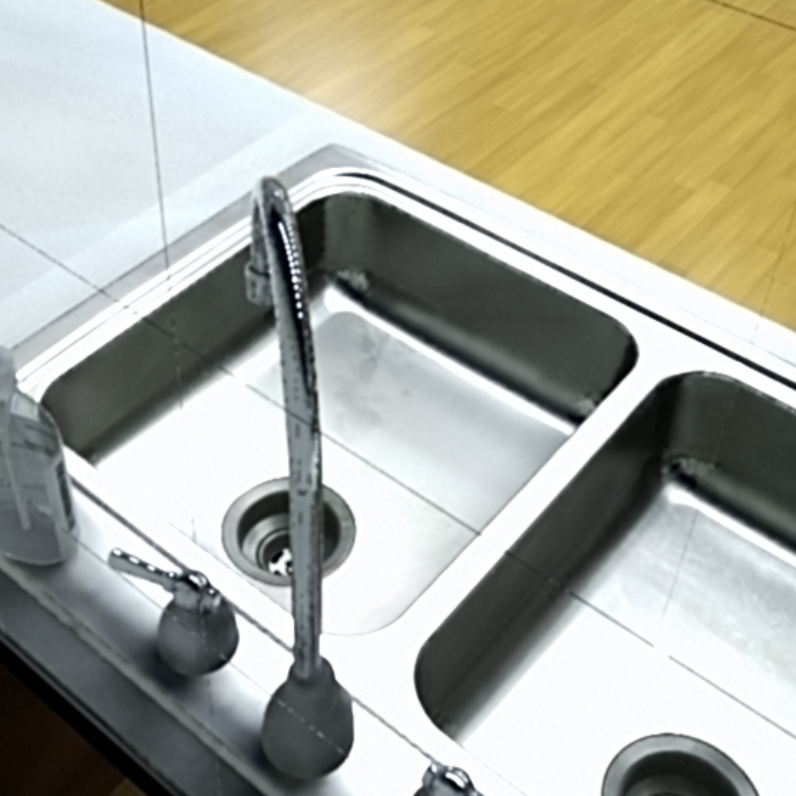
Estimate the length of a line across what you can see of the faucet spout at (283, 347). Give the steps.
Actual size ≈ 26.8 cm
Opposite edges: (263, 176), (321, 654)
Apparent size = sqrt((321 - 263)^2 + (654 - 176)^2) = 482 px
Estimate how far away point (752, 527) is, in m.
1.05
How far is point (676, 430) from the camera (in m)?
1.06
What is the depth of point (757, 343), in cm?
104.8
